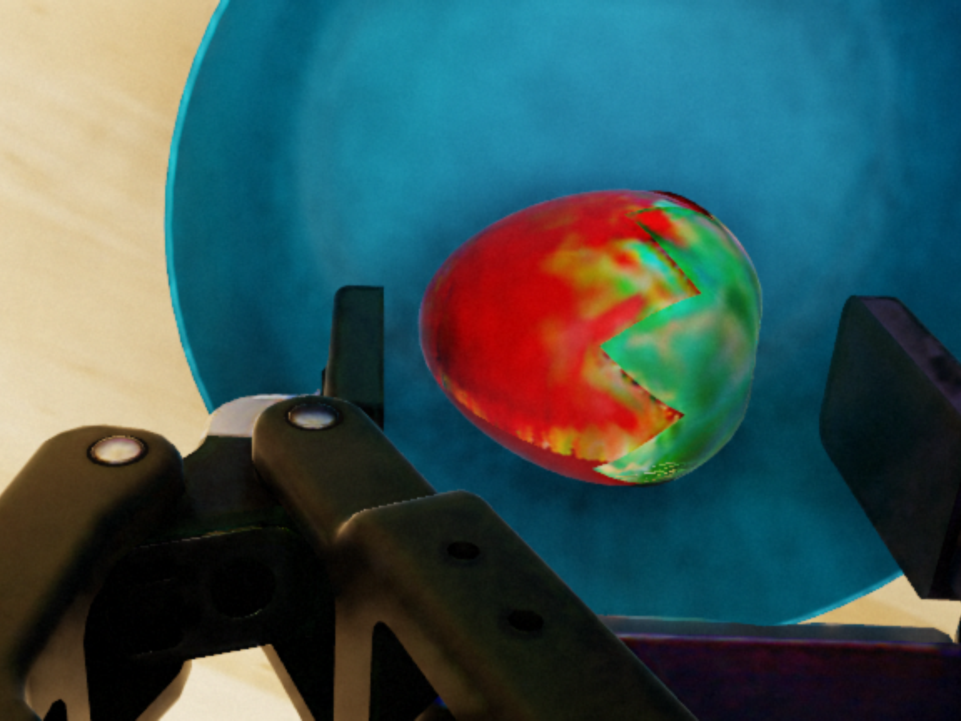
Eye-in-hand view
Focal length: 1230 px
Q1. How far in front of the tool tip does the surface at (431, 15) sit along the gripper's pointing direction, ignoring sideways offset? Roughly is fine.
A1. ~3 cm

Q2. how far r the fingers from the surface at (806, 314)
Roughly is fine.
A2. ~5 cm

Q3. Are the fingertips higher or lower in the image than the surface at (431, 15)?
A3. lower

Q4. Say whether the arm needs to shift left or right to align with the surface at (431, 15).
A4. left

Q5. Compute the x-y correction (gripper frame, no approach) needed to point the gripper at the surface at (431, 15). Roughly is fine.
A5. 2 cm to the left, 4 cm up

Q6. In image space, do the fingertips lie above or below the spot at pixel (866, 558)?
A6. above

